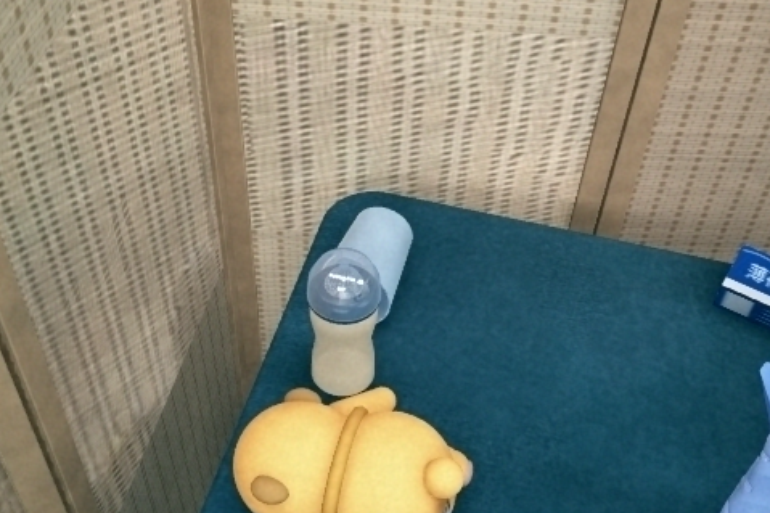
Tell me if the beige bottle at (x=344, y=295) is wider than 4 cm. Yep.
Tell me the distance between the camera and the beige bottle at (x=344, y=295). About 78.4 cm.
